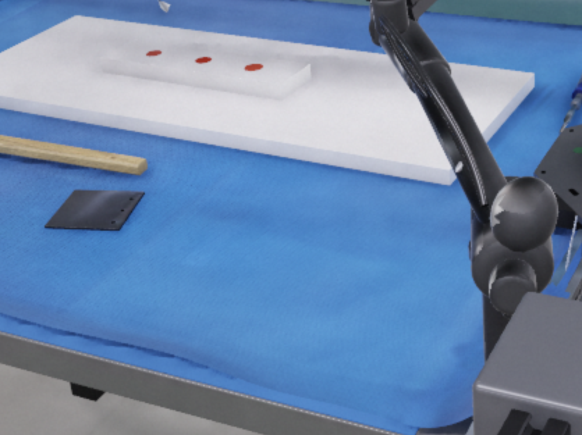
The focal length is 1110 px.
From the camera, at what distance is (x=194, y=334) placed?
77.6 cm

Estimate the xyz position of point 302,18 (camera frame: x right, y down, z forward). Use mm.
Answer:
(13, -238, 1318)

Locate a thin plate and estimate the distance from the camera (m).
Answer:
[92,211], 0.936 m

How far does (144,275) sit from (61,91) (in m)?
0.36

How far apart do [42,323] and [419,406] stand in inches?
10.86

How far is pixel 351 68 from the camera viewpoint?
3.695ft

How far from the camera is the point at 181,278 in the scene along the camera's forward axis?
33.01 inches

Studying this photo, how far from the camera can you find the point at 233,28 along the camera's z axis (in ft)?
4.29

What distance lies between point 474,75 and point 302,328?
16.51 inches

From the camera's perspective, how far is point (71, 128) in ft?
3.59

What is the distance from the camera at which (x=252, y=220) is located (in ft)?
2.97

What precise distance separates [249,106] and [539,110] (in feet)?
0.91

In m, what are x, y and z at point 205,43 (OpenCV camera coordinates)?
(-0.094, -0.192, 1.225)

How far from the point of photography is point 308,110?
1045 millimetres

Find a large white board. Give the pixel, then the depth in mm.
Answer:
(198, 89), 1112 mm

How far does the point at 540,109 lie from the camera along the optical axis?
3.406 ft
